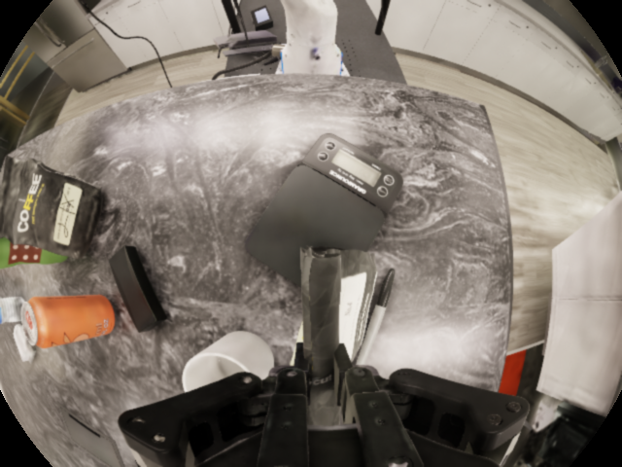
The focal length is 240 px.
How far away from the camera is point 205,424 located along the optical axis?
0.061 m

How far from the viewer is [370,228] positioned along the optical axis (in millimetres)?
274

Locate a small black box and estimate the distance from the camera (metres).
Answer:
(133, 290), 0.260 metres

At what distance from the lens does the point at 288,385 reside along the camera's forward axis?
0.078 meters

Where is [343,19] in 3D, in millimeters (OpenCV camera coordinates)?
(128, -839, 674)

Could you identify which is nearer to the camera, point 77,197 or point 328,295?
point 328,295

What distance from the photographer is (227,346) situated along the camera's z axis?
0.209 metres

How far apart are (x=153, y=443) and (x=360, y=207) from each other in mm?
276

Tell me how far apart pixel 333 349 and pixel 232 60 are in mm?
852

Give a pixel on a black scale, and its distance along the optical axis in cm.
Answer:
(302, 212), 27.7 cm

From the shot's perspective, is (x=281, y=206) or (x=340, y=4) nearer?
(x=281, y=206)

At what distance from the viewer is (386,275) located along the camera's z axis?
286 mm

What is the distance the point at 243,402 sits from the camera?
7.6cm

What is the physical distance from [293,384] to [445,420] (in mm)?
62

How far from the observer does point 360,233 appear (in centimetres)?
27.3

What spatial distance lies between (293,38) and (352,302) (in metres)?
0.511

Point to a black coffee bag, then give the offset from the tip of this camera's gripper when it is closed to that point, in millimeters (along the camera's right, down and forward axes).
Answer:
(48,210), offset (-398, -109, 69)

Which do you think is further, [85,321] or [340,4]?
[340,4]

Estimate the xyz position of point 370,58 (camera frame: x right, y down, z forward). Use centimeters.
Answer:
(19.9, -58.0, 63.4)

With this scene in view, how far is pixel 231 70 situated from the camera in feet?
1.863

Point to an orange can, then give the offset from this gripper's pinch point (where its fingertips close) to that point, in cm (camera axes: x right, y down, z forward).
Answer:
(87, 322), offset (-31.3, 4.8, 8.0)
